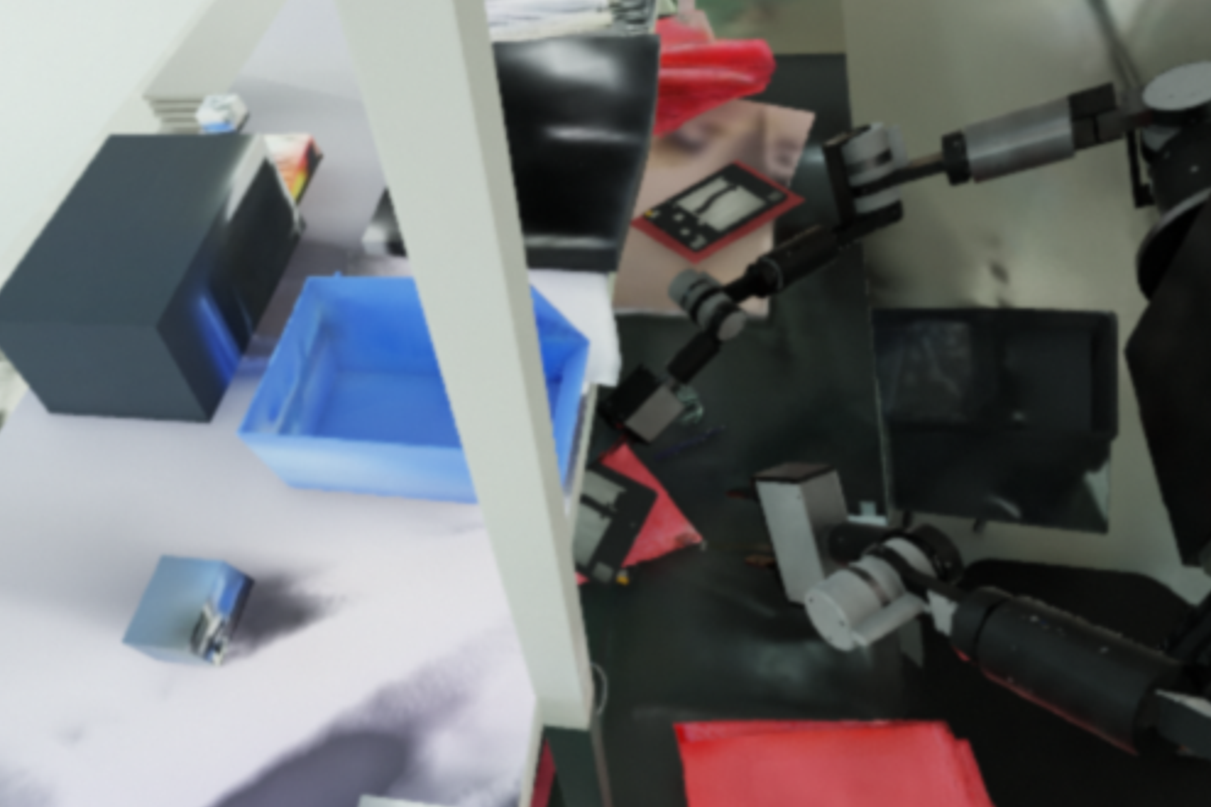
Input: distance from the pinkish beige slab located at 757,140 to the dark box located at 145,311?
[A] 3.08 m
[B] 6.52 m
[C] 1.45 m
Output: C
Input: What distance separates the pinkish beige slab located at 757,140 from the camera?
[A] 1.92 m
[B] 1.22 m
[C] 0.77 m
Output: A
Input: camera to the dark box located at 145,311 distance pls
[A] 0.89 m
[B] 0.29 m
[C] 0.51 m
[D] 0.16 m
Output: A
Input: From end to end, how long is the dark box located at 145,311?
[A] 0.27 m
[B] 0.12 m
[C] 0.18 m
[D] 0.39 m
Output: D
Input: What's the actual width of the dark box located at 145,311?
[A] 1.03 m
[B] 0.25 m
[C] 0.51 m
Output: B
